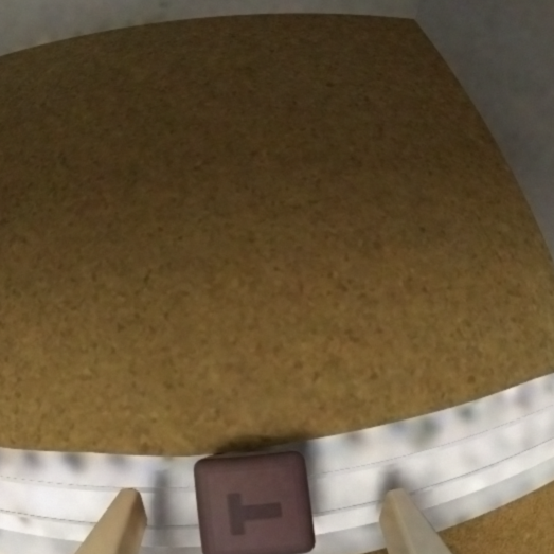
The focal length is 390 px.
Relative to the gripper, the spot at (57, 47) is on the left.
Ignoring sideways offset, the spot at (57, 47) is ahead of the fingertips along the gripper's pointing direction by 19 cm.
